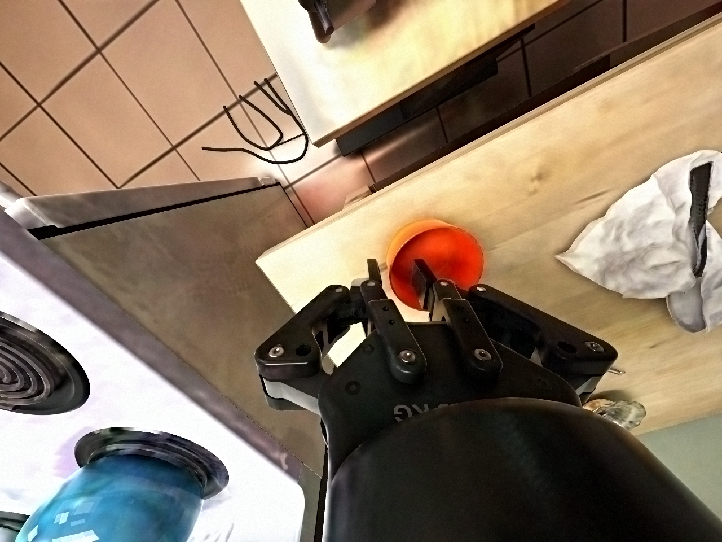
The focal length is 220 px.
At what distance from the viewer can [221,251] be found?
1.562ft

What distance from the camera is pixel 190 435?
0.33 metres

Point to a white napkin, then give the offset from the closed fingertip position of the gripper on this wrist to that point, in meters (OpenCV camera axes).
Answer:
(629, 265), offset (0.246, -0.006, 0.051)

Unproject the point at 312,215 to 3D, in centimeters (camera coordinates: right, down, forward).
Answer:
(-23.8, -27.4, 108.4)

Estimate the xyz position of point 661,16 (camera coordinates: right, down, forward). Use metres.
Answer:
(1.110, -0.939, 0.813)

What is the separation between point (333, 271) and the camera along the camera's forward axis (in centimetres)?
22.5

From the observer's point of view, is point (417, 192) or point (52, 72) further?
point (52, 72)

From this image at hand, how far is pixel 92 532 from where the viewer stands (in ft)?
0.86

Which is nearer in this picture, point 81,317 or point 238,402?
point 81,317

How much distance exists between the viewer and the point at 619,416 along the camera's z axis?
319 millimetres

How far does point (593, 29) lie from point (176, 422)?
5.486 ft

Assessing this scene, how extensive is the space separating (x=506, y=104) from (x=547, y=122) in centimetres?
104.2

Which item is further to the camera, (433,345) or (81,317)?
(81,317)

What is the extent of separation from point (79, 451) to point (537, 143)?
2.320 feet

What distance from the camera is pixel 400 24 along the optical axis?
0.606 ft

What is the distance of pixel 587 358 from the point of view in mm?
78

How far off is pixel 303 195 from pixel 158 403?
3.019 ft

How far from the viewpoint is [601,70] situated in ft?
2.51
